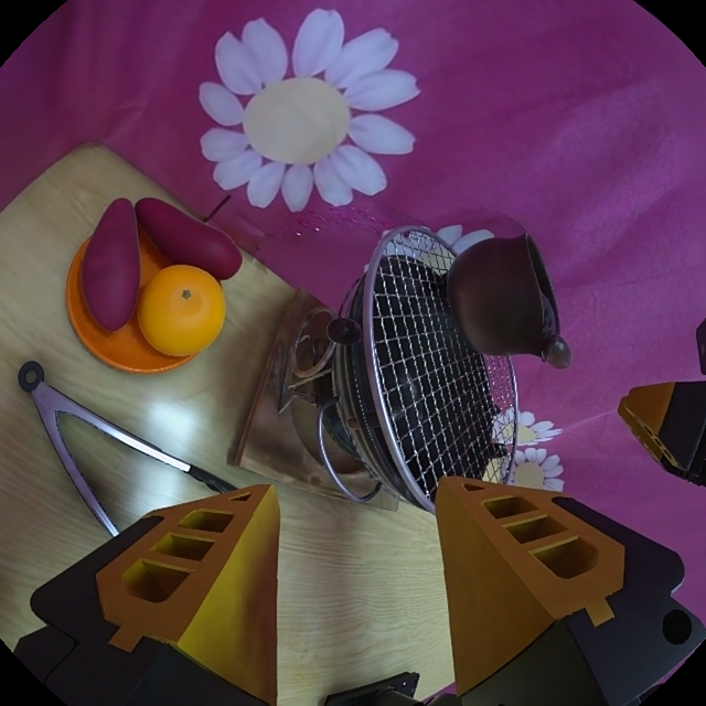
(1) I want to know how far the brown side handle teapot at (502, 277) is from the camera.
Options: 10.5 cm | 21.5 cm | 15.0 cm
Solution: 21.5 cm
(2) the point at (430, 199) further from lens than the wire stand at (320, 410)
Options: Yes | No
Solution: Yes
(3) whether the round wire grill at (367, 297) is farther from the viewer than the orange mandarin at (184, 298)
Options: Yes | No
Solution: No
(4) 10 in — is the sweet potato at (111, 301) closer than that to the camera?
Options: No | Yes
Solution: Yes
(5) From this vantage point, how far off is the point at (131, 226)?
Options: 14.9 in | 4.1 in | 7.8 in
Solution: 7.8 in
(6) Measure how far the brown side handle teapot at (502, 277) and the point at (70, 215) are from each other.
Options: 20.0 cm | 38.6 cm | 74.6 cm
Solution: 38.6 cm
